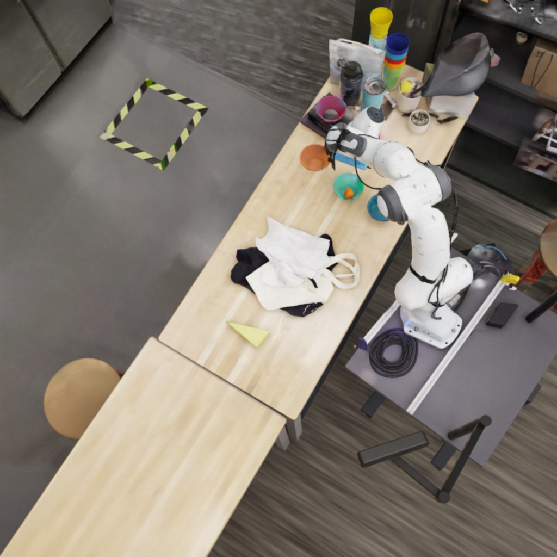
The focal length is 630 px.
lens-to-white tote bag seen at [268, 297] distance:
2.36 m
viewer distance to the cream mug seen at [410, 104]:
2.55 m
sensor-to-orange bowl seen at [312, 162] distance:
2.48 m
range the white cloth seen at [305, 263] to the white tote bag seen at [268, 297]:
0.19 m
